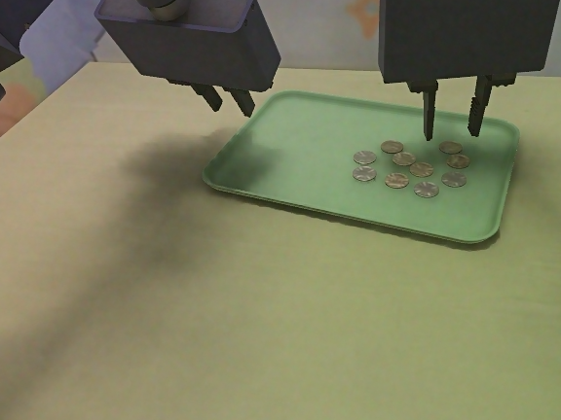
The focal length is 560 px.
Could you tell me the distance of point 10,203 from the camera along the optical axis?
586mm

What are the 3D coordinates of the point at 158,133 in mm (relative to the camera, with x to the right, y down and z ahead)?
(-142, -89, 666)

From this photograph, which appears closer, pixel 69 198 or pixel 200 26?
pixel 200 26

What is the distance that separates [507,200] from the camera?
515mm

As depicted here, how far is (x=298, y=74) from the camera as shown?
751mm

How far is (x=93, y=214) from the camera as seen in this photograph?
1.835 feet

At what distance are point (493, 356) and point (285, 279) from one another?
0.170 metres

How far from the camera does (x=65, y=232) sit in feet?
1.776

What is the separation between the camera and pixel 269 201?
548 millimetres

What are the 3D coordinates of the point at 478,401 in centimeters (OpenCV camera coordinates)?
(13.1, 12.6, 36.5)

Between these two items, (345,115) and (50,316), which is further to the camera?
(345,115)

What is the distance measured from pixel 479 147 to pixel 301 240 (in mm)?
226

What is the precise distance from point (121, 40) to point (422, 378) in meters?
0.397

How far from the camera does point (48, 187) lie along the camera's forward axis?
602 mm

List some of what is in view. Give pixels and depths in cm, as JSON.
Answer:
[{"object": "green tray", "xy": [272, 156], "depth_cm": 60.4}]

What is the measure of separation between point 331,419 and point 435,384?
2.96 inches

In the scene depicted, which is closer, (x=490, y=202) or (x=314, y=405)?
(x=314, y=405)

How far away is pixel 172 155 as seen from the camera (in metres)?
0.628
